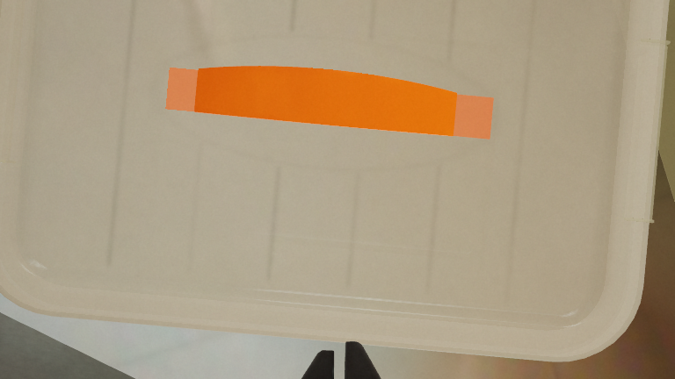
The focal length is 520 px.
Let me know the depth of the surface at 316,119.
24 centimetres

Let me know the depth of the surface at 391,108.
25 centimetres

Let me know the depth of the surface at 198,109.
26 centimetres

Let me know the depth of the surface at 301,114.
24 centimetres

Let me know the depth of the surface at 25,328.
37 centimetres

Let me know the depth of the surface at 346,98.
24 centimetres

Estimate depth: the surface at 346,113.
24 centimetres

